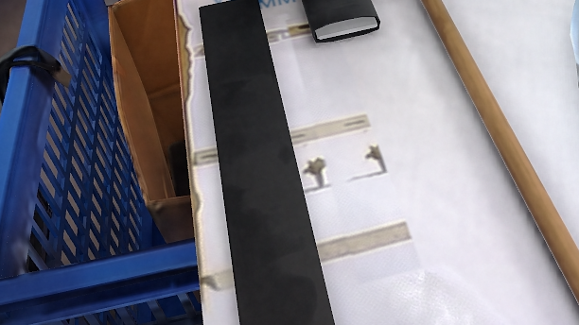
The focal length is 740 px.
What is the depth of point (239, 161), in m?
0.36
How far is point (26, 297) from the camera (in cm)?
63.9
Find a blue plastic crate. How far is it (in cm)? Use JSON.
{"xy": [26, 105], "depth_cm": 82.0}
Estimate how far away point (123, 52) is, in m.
0.99
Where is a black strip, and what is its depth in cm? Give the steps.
Location: (283, 232)
Edges: (223, 196), (300, 179)
Span in the image = sqrt((300 - 223)^2 + (196 - 179)^2) = 79 px
Physical span ≈ 3.7 cm
Depth = focal length * physical span / span in the image = 740 * 3.7 / 79 = 34.7 cm
